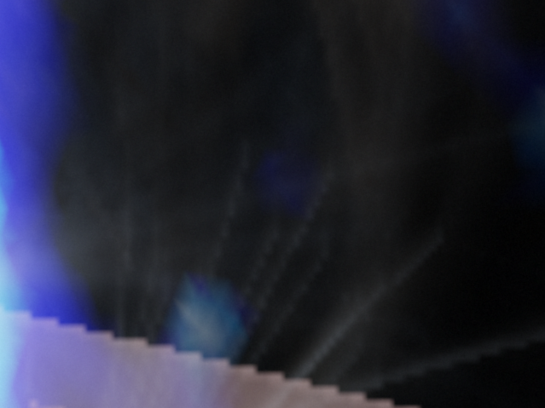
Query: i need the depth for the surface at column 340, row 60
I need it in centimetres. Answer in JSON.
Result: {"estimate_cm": 20.9}
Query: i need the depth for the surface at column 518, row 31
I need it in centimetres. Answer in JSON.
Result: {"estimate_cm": 16.9}
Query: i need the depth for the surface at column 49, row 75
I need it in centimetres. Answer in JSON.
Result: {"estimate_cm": 29.5}
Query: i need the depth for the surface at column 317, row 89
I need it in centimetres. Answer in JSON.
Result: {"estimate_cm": 21.8}
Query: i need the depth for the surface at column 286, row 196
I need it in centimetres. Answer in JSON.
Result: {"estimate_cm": 24.0}
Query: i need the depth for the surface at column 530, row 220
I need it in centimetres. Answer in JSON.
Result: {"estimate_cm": 18.3}
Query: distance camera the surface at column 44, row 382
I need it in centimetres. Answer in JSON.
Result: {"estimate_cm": 36.4}
